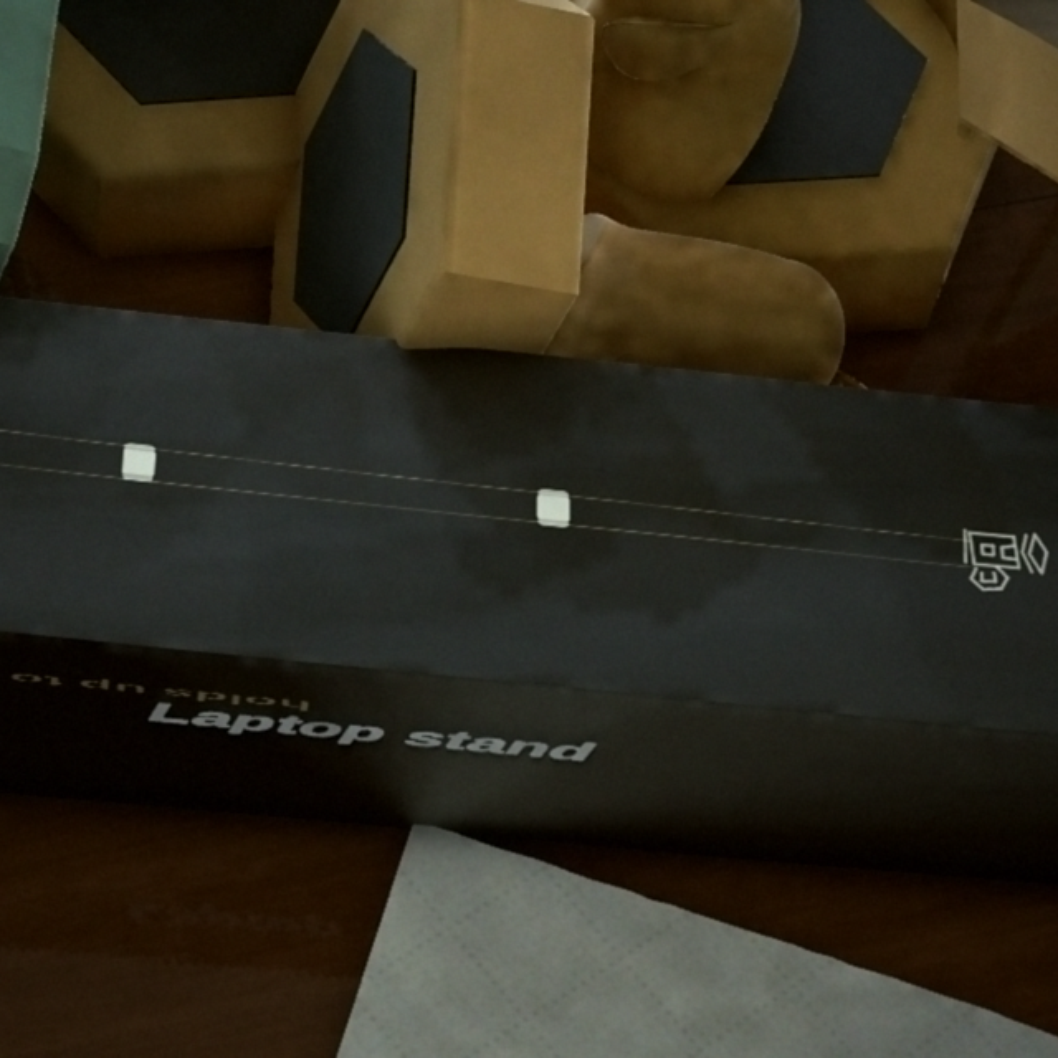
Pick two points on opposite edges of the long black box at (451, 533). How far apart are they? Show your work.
True size ≈ 10.1 cm
Opposite edges: (422, 824), (471, 347)
Size in the image = √((471 - 422)² + (824 - 347)²) = 480 px
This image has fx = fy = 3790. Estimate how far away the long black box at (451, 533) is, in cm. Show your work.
Depth = focal length × true size / size in the image = 3790 × 10.1 / 480 = 79.7 cm
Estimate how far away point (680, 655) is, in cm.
76.2
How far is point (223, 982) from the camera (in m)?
0.783
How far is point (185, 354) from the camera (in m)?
0.788
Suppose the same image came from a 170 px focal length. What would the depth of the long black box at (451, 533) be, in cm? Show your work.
Depth = focal length × true size / size in the image = 170 × 10.1 / 480 = 3.6 cm
